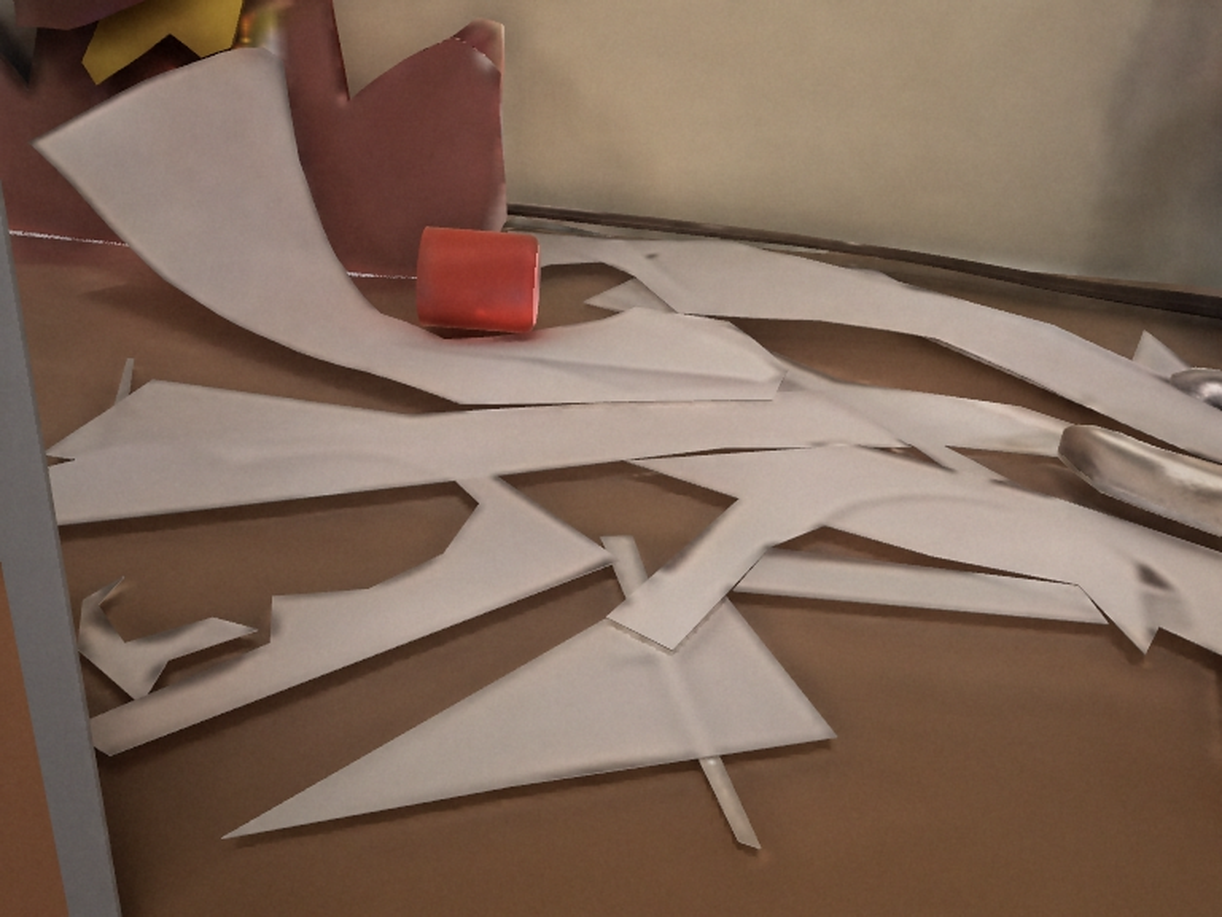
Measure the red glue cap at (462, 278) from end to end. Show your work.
True size ≈ 2.3 cm
Edge pixels: (417, 275), (539, 284)
Size in the image = √((539 − 417)² + (284 − 275)²) = 122 px
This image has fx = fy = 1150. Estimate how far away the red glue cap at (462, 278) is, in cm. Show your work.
Depth = focal length × true size / size in the image = 1150 × 2.3 / 122 = 21.7 cm
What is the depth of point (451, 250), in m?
0.212
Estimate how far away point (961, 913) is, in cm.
10.9
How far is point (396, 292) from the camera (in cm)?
24.8
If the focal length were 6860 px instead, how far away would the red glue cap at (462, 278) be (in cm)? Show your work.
Depth = focal length × true size / size in the image = 6860 × 2.3 / 122 = 129.3 cm
